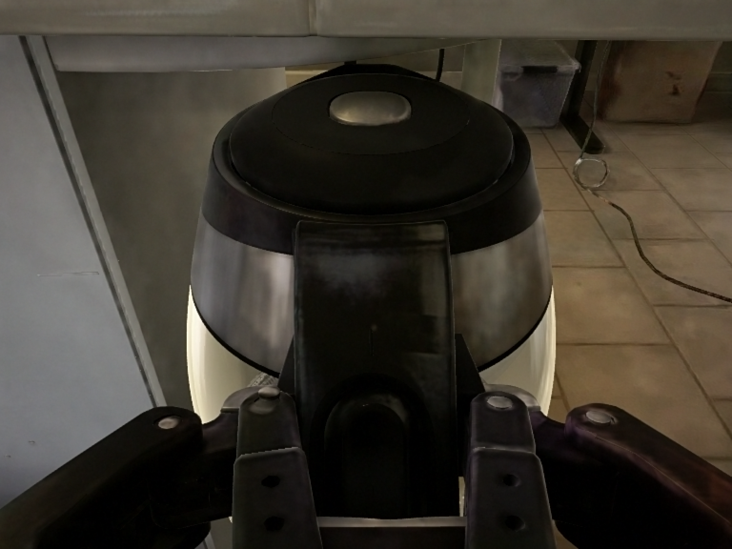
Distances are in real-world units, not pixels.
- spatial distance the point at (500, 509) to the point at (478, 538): 7 millimetres
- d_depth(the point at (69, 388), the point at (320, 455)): 195 millimetres
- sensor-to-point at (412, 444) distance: 111 millimetres
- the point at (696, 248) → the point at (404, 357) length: 1774 millimetres
